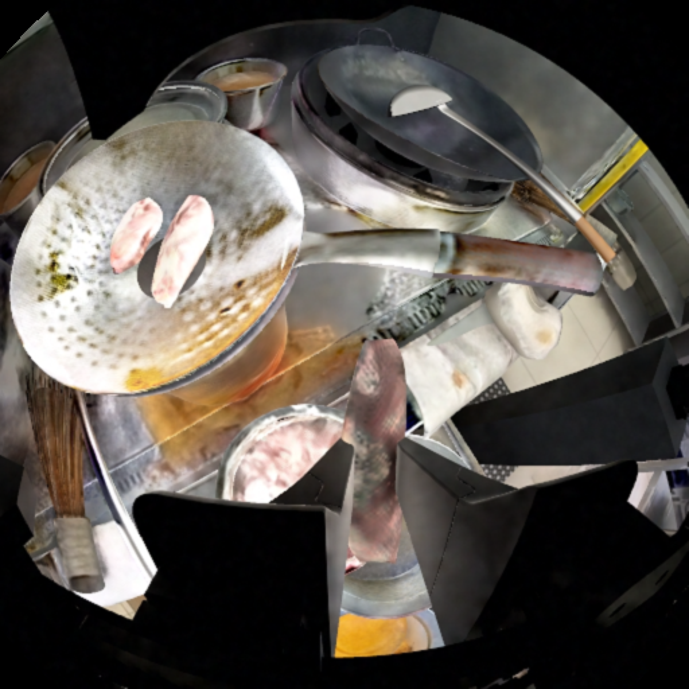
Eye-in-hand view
the white cloth towel near [526, 324] camera range (centimetres): 34.1
the wok brush near [57, 462] observed depth (centimetres): 22.7
farther from camera (the perforated skimmer near [81, 330] vs the steel ladle near [411, 96]): steel ladle
the spot at [477, 47] depth estimate (centimetres): 49.6
